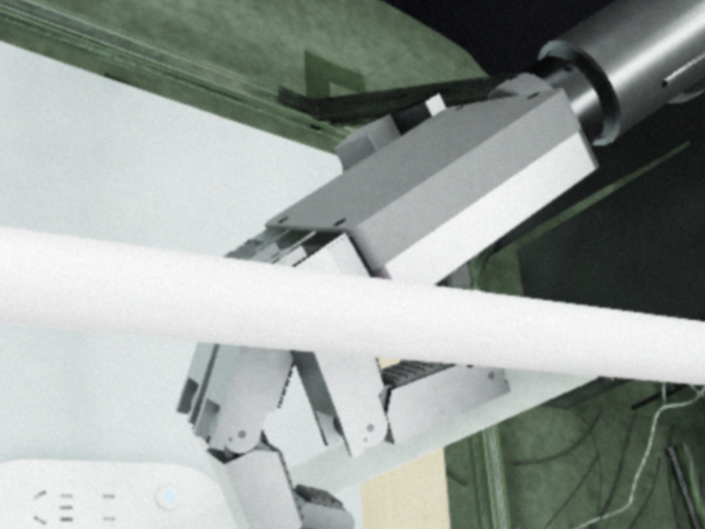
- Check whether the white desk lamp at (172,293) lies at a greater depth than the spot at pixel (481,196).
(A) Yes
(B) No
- (B)
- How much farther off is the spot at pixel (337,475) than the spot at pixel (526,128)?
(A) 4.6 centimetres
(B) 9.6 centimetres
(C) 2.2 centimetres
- (B)
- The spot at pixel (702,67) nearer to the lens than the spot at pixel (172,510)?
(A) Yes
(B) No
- (A)
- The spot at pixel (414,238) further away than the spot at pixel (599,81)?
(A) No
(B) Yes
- (A)
